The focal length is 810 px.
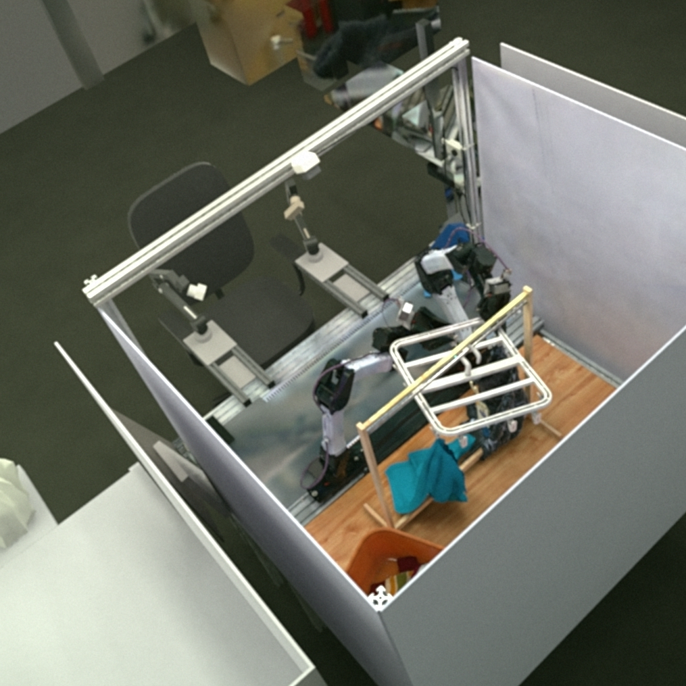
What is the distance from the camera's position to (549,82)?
2.306 metres

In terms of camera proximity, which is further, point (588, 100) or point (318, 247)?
point (318, 247)

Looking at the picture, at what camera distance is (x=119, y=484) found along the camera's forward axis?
2795 millimetres

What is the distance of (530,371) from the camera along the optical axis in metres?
2.205

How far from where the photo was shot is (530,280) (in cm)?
278.1

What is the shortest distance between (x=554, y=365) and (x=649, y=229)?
2.267 ft

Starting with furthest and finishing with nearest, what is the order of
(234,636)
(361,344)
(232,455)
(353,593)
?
(361,344) → (234,636) → (232,455) → (353,593)

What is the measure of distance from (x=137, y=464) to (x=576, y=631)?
167.6 cm

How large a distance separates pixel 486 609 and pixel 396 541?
65.3cm

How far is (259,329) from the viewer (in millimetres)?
3498

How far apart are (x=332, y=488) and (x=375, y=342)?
1.665 ft

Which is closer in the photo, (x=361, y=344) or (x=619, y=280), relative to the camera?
(x=619, y=280)

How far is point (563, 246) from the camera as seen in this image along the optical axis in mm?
2514

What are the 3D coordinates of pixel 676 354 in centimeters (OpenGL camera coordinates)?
(66.8, -2.3, -162.8)

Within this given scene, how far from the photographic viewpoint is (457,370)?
276.4 centimetres

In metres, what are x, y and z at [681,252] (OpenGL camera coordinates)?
(0.884, 0.236, -2.121)

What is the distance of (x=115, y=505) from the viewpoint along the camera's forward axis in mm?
2743
